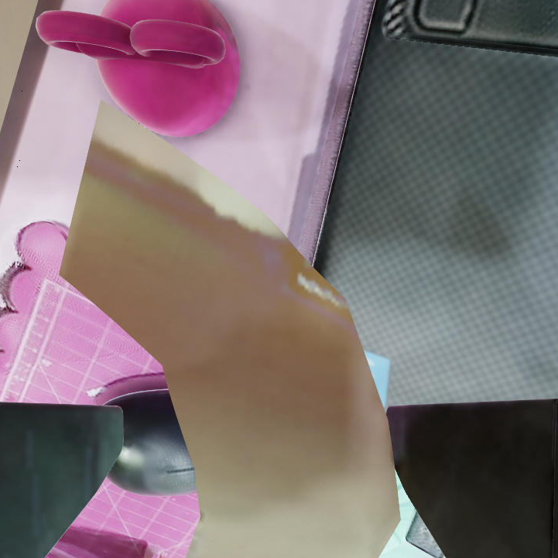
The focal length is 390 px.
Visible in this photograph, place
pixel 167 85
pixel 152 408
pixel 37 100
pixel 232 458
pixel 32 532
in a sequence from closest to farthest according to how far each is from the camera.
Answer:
pixel 32 532 < pixel 232 458 < pixel 167 85 < pixel 37 100 < pixel 152 408

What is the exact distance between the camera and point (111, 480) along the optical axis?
0.638ft

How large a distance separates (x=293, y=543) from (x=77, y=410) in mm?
62

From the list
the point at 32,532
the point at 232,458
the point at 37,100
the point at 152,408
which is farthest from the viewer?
the point at 152,408

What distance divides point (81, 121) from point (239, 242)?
135mm

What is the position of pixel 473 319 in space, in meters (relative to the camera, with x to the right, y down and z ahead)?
(0.063, 0.013, 0.128)

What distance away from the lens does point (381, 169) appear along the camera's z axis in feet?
0.420

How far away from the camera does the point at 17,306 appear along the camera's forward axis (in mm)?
192

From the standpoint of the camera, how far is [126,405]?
192 millimetres

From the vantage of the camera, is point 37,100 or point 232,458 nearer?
point 232,458

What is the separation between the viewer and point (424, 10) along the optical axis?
0.113 metres

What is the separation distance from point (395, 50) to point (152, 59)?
0.074m

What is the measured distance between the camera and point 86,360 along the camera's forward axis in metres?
0.203

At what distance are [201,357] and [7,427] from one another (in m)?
0.032

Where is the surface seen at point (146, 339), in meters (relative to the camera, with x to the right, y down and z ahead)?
(-0.025, 0.011, 0.074)

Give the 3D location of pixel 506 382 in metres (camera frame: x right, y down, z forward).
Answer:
(0.074, 0.034, 0.129)

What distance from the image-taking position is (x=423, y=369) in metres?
0.139

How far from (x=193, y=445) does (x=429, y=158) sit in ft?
0.342

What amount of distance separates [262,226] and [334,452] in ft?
0.166

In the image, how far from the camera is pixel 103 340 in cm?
19.9

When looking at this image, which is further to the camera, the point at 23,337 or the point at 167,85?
the point at 23,337

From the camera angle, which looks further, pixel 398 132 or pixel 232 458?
pixel 398 132

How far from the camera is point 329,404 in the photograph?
8.1cm
